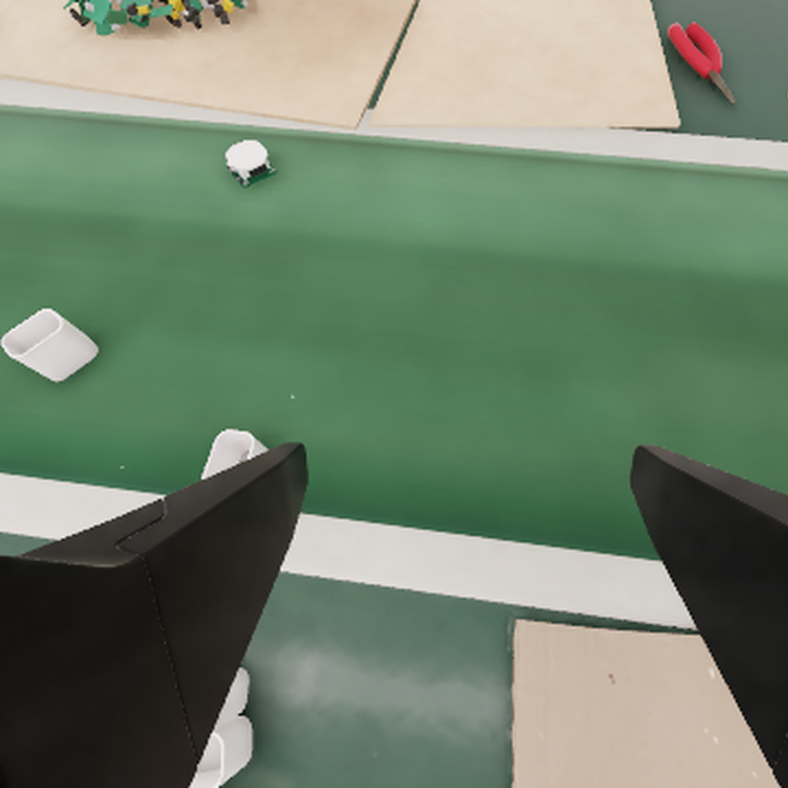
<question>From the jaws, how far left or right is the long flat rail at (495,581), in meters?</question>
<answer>Estimate: 0.032 m right.</answer>
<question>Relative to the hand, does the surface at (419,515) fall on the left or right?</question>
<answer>Going by the photo, left.</answer>
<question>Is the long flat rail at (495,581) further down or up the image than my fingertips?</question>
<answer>In the image, the long flat rail at (495,581) appears further down.</answer>
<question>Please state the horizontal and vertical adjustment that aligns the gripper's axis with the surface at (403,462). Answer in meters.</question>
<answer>Move 0.034 m left and 0.121 m down.</answer>
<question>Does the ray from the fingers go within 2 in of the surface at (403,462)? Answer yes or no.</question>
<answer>No.</answer>
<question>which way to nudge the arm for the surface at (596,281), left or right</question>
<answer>Right, I think.</answer>
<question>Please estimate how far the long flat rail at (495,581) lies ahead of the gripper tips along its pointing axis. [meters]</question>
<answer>Approximately 0.163 m.</answer>
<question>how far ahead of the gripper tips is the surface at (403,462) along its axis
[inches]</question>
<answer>8.8 in along the approach axis.</answer>
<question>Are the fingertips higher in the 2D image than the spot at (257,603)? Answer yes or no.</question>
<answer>Yes.</answer>
